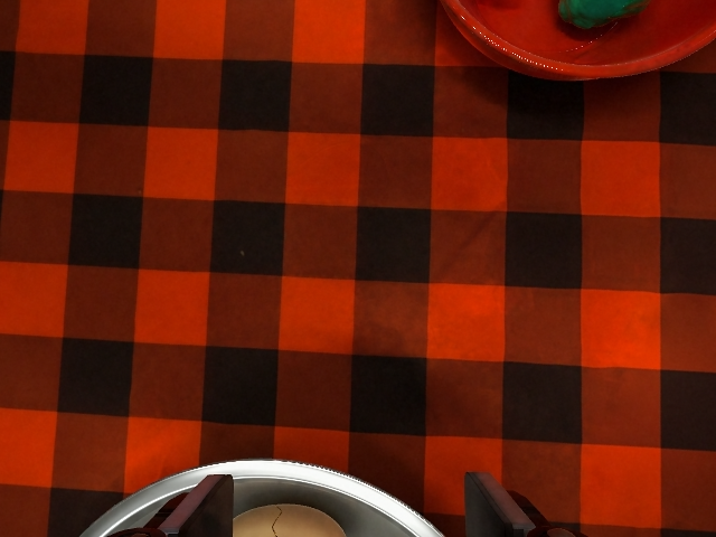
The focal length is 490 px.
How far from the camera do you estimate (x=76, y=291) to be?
10.63 inches

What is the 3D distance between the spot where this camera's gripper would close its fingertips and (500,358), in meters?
0.142

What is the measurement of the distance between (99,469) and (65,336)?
7.4cm

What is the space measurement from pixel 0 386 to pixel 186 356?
104 millimetres

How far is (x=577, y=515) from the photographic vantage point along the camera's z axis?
252 mm

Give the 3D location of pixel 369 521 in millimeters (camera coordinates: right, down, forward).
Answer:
(6, 127, 245)

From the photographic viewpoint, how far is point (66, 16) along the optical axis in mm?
281

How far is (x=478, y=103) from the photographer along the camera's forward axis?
0.878 ft

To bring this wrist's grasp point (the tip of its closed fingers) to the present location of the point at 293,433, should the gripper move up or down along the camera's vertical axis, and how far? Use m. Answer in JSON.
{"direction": "down", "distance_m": 0.021}

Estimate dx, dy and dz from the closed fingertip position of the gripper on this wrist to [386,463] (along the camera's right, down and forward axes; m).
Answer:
(0.017, 0.036, 0.116)

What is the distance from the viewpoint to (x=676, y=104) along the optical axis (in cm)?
26.3

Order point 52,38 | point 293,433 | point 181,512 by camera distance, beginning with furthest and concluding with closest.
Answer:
point 52,38, point 293,433, point 181,512

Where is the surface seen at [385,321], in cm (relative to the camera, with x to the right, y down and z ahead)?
(1.5, 2.8, 26.2)

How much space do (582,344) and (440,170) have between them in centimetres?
11.8

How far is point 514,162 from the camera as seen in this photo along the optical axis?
0.265m

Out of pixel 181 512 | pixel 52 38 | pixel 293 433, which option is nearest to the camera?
pixel 181 512

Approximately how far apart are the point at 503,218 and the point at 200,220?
0.165 m

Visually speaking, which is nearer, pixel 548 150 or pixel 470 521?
pixel 470 521

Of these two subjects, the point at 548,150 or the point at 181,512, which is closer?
the point at 181,512

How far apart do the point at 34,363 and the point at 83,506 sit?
82 millimetres

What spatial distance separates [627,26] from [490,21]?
7.2cm

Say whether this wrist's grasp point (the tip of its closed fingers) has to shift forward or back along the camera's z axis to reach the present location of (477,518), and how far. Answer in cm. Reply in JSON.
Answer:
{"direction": "back", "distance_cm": 2.2}

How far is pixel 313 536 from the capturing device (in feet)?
0.726

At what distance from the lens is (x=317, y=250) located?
26.6 centimetres

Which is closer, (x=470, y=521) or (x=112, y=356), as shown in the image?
(x=470, y=521)

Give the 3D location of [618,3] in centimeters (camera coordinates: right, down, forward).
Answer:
(12.4, -12.6, 23.3)

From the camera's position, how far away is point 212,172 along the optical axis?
271mm
